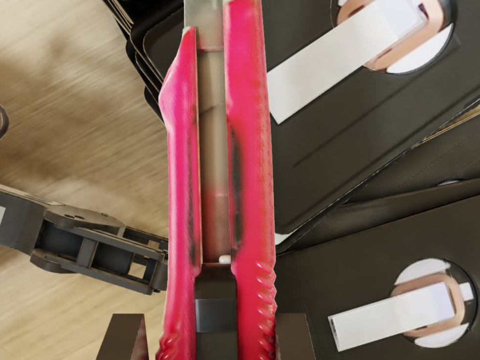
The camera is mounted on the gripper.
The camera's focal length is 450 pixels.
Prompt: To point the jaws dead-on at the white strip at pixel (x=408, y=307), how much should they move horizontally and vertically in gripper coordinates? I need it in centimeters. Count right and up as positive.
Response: 10.5, -7.8

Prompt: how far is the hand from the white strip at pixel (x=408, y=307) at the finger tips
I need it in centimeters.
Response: 17.4

